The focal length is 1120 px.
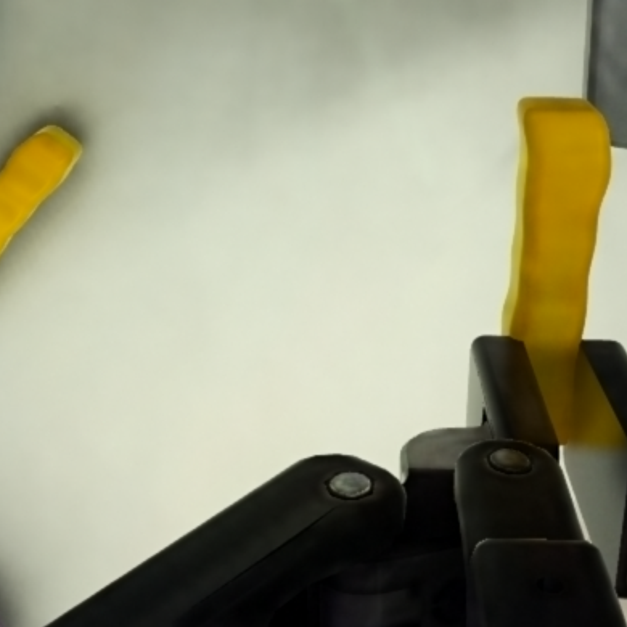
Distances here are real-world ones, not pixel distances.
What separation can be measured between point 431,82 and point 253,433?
10.5 centimetres

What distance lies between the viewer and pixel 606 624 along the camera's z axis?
0.093 meters

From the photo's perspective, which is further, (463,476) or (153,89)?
(153,89)

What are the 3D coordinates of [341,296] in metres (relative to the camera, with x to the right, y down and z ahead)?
(0.007, -0.004, 0.292)

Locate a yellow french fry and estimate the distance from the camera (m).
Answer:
(552, 232), 0.159 m

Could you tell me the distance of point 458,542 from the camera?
0.123 m

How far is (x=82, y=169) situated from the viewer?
0.281m

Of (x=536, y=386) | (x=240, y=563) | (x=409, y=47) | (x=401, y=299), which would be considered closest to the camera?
(x=240, y=563)

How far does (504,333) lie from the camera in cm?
17.2

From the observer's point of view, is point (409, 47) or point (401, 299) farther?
point (401, 299)

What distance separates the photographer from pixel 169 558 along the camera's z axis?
10.9 cm

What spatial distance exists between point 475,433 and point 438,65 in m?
0.147

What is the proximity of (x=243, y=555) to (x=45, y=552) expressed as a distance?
227mm

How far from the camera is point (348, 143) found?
0.910 feet

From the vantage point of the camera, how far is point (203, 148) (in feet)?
0.914

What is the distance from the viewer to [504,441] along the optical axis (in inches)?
5.16

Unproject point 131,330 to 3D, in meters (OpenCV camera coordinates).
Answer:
(-0.048, 0.004, 0.296)

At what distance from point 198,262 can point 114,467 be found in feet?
0.212
